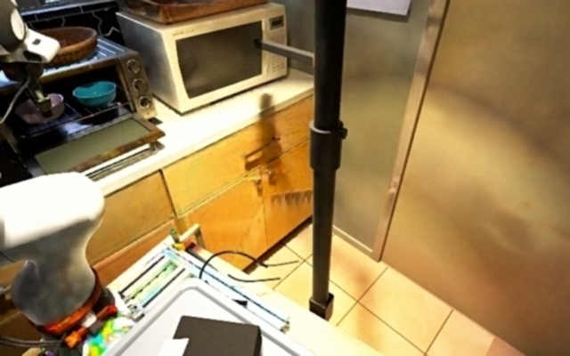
Input: What is the direct line distance between the surface at (485, 109) and the teal bowl at (106, 92)?
Output: Roughly 1.23m
Input: Along the viewing direction, how far away is the wooden drawer at (236, 148)?
Output: Roughly 1.22m
Input: From this vantage point, how far off is the teal bowl at (106, 92)?
Output: Roughly 1.02m
